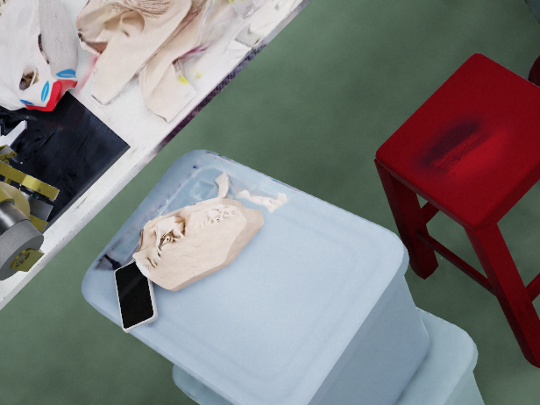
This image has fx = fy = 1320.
the white printed bag at (30, 29) distance to camera:
2.69 meters
spatial distance the white printed bag at (30, 29) to the beige cloth at (214, 238):
0.63 meters
dist the phone at (141, 295) to pixel (227, 223):
0.21 meters
depth at the beige cloth at (214, 238):
2.43 meters
distance from camera to the phone at (141, 295):
2.46 meters
pixel (132, 273) depth:
2.50 meters
